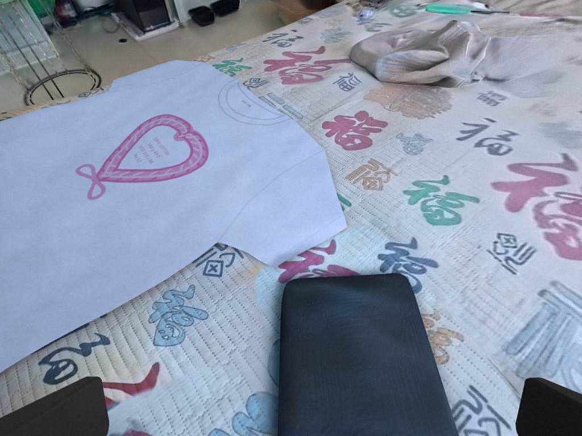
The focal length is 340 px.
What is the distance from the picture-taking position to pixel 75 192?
0.587 meters

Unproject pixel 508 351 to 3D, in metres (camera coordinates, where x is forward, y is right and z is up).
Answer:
(0.380, 0.244, -0.150)

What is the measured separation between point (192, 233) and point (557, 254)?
20.07 inches

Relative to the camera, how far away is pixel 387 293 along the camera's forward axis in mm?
412

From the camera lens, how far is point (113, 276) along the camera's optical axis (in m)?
0.476

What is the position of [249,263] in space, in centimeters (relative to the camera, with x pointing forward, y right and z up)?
(47.8, -5.8, -6.4)

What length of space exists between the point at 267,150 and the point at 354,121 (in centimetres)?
19.2

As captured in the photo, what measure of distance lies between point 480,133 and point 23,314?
2.540ft

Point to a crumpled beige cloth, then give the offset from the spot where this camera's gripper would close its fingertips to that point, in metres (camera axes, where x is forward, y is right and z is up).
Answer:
[431,64], offset (0.608, 0.276, 0.348)

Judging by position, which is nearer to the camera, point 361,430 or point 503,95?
point 361,430

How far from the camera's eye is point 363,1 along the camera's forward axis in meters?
1.028

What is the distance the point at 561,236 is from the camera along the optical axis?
0.474m

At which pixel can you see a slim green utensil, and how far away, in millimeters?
(436, 7), 988 millimeters

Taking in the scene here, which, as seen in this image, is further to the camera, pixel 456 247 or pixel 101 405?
pixel 456 247

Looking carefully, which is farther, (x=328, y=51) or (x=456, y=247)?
(x=328, y=51)

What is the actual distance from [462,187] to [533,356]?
0.258 m

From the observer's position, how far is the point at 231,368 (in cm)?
39.0

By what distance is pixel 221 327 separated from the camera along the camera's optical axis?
1.380 ft

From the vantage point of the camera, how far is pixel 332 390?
1.131 ft
